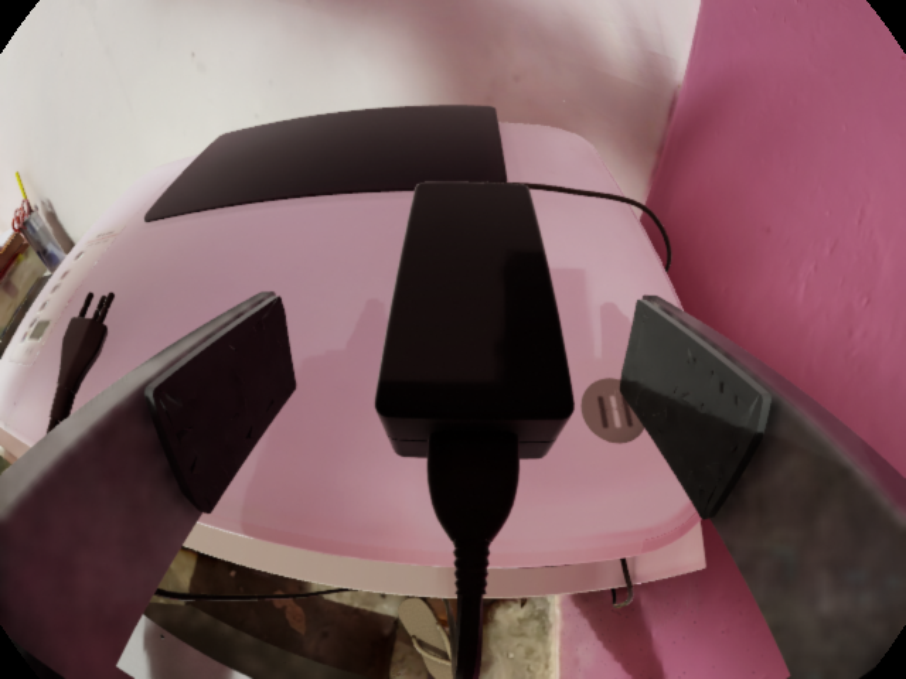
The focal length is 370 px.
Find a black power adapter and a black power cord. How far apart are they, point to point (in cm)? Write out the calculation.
Black power adapter: at (506, 398), depth: about 7.7 cm
Black power cord: at (472, 620), depth: about 5.9 cm
Gap in the image plane: about 4.5 cm
Depth gap = 7.7 - 5.9 = 1.8 cm
Distance = sqrt(gap in the image plane^2 + depth gap^2) = sqrt(4.5^2 + 1.8^2) = 4.8 cm
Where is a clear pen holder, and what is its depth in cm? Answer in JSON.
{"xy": [47, 255], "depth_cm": 38.9}
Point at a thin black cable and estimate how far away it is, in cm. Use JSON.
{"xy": [547, 188], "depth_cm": 16.8}
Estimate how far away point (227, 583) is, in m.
0.725
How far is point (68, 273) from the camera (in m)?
0.165
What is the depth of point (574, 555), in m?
0.082
